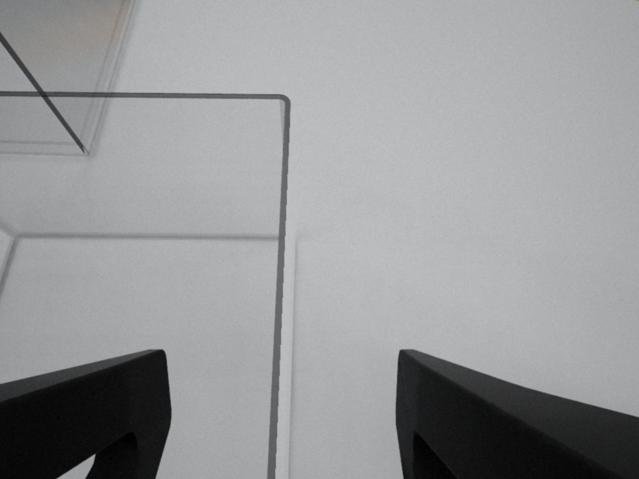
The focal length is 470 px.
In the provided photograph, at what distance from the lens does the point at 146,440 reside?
7.0 cm

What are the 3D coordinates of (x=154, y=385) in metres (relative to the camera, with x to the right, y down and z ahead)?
(-0.026, 0.023, 0.074)

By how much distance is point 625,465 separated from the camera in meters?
0.026

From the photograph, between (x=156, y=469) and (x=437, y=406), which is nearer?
(x=437, y=406)

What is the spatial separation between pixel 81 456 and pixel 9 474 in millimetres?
12

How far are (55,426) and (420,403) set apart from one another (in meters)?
0.043

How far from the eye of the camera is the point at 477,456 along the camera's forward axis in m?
0.042

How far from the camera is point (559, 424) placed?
0.111ft

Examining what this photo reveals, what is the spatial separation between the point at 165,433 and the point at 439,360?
4.8cm

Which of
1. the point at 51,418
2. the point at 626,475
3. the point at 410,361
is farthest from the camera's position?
the point at 410,361

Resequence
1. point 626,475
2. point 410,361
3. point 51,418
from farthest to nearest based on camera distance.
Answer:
point 410,361 > point 51,418 > point 626,475

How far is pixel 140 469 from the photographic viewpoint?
0.068 meters

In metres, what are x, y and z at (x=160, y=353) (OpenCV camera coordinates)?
(-0.026, 0.019, 0.077)

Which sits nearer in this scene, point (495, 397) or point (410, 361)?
point (495, 397)

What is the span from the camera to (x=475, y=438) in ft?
0.140

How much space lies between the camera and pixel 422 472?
0.065 metres

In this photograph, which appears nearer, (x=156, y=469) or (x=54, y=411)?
(x=54, y=411)

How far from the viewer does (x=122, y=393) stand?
6.2 centimetres

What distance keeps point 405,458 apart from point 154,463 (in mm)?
39

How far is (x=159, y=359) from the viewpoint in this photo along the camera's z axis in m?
0.076

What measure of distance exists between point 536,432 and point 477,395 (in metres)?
0.011

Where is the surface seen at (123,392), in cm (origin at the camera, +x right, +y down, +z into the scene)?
(-2.6, 2.1, 6.2)
